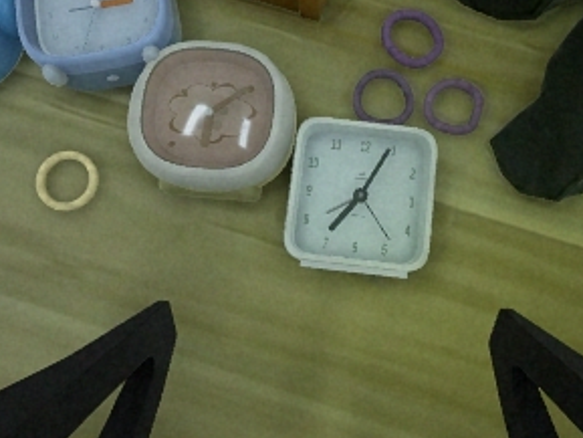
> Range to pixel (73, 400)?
3.0 in
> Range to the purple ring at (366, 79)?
11.0 in
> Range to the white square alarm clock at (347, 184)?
9.5 in
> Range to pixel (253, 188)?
10.4 in
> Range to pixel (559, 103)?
9.5 in
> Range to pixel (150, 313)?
4.2 in
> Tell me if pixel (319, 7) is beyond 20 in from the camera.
no
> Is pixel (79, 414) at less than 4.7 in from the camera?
yes
